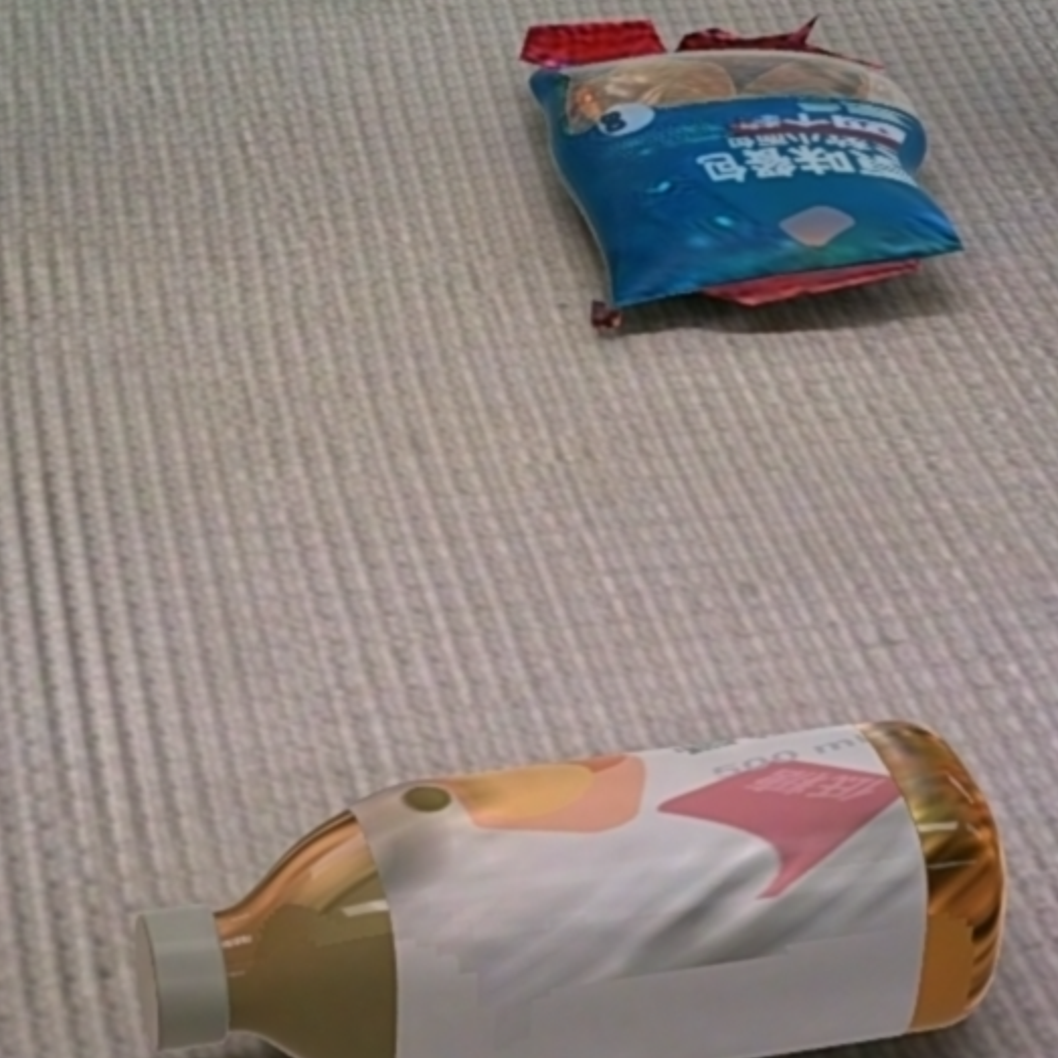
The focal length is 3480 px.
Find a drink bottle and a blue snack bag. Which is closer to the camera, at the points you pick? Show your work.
Drink bottle: pixel (456, 1004), depth ≈ 72.6 cm
Blue snack bag: pixel (820, 183), depth ≈ 108.4 cm
Comparison: 72.6 < 108.4
Closer to the camera: drink bottle
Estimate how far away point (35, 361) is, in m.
1.034
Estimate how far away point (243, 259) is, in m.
1.095
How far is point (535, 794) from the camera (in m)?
0.752
